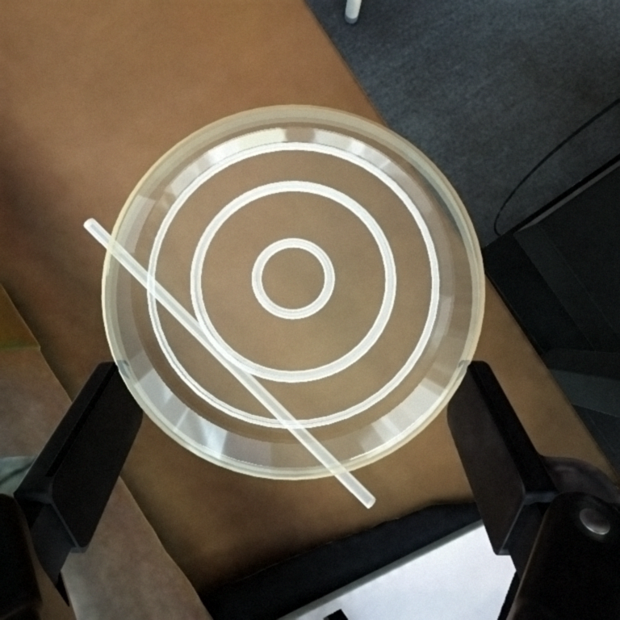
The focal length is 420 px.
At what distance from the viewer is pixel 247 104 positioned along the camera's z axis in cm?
21.4

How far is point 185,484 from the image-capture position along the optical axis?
0.205m

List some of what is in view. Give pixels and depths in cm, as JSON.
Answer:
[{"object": "drinking straw", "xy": [345, 479], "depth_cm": 20.0}]

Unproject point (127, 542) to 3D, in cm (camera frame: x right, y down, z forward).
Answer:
(-7.2, 9.2, 16.8)

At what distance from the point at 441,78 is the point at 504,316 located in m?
0.906

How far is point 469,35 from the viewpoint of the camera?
93.7 centimetres

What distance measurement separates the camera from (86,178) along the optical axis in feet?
0.693

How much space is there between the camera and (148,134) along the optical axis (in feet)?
0.698

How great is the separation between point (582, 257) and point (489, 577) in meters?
0.687

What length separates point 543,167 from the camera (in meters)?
0.925

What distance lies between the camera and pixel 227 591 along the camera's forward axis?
0.196 m

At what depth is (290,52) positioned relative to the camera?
21.5cm

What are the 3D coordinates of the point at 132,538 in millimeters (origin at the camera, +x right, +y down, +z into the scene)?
(-72, 92, 171)

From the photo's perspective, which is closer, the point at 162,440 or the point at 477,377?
the point at 477,377

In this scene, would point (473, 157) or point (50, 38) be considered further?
point (473, 157)

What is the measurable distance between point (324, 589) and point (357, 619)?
0.018 m

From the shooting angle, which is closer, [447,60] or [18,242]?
[18,242]

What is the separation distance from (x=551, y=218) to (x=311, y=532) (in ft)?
2.338
